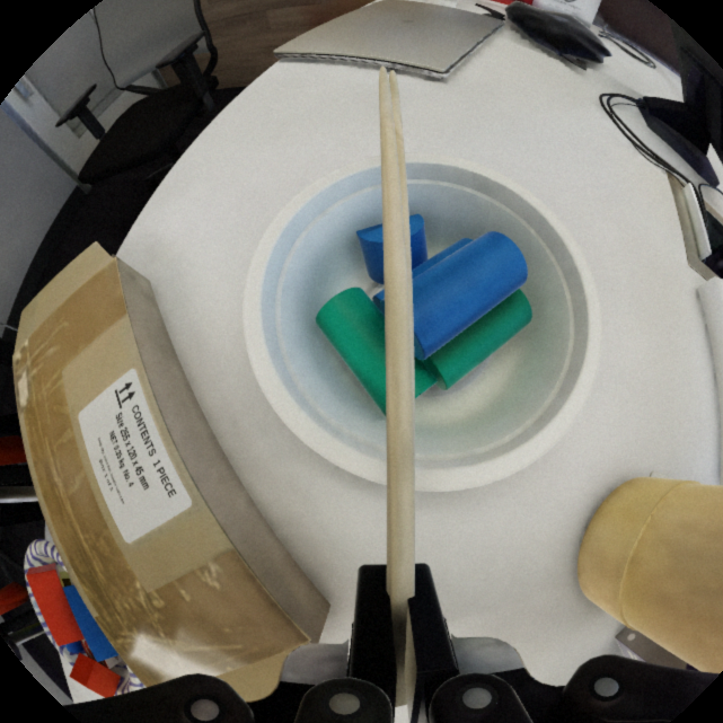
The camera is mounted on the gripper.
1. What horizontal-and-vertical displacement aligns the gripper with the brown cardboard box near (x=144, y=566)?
Roughly 11.6cm to the left and 3.6cm down.
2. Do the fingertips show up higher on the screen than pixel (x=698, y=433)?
No.
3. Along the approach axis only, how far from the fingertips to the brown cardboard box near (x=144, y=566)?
Estimated 3.5cm.
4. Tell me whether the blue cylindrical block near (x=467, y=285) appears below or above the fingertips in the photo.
The blue cylindrical block near (x=467, y=285) appears above the fingertips in the photo.
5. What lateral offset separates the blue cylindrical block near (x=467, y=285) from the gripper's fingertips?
Around 3.0cm to the right.
